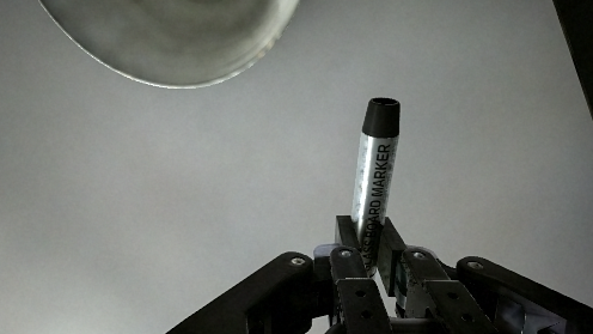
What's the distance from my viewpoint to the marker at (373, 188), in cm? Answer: around 13.6 centimeters
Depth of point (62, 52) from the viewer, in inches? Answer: around 8.6 inches
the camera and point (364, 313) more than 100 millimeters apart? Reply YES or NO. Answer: NO
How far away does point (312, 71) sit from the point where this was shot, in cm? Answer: around 21.1 centimeters
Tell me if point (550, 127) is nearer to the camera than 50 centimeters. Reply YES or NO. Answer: YES
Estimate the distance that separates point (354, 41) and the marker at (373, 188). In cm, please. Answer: around 10.8 centimeters
